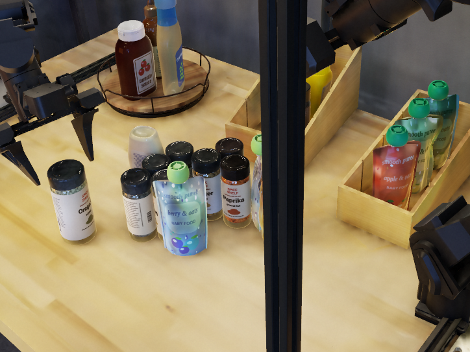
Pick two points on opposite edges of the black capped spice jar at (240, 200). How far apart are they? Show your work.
Physical size ≈ 4.4 cm
Edges: (222, 201), (251, 200)
Size in pixels = √((251 - 222)² + (201 - 200)²) = 29 px
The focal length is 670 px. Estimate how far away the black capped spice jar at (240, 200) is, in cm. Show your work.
Depth = focal length · physical size / size in pixels = 670 · 4.4 / 29 = 101.7 cm
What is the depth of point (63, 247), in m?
1.03
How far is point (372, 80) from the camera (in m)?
1.52
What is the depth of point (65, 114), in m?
1.00
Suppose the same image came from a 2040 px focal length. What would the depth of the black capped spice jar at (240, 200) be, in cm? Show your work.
Depth = focal length · physical size / size in pixels = 2040 · 4.4 / 29 = 309.5 cm
